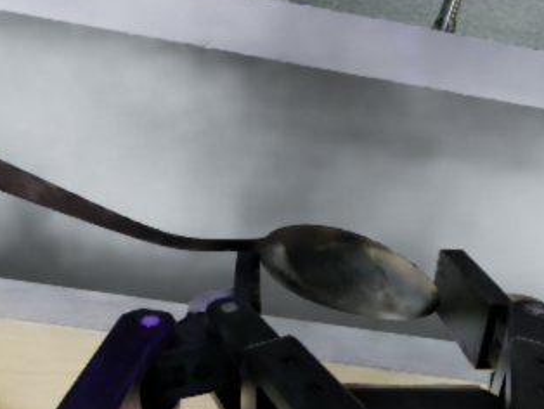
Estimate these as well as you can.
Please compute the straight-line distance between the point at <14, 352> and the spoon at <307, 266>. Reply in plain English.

I get 12.4 centimeters.

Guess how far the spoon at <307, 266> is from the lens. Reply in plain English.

I'd estimate 16.5 centimeters.

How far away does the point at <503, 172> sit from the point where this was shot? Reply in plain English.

The camera is 32.8 centimeters from the point at <503, 172>.

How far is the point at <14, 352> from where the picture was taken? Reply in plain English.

Approximately 18.8 centimeters.

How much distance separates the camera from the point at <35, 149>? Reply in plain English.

Roughly 30.3 centimeters.

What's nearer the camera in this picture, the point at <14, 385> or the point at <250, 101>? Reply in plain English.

The point at <14, 385> is closer.

